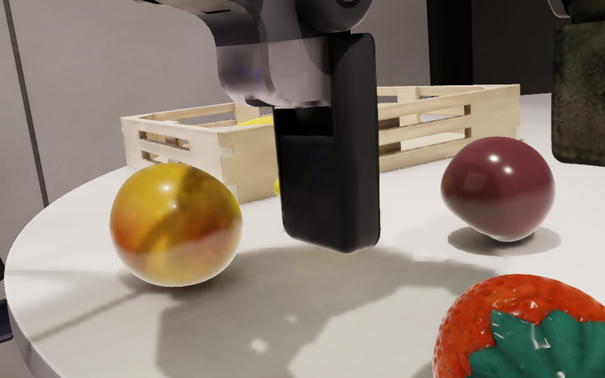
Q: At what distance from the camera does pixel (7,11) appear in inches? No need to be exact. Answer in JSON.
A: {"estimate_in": 45}
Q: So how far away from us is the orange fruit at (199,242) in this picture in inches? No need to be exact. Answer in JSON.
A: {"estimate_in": 10}
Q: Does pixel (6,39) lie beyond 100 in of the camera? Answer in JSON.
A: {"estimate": false}
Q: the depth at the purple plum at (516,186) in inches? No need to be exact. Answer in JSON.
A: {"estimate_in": 10}
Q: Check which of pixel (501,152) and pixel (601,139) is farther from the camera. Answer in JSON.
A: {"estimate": "pixel (501,152)"}
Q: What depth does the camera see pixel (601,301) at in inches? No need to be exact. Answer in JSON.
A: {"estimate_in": 9}
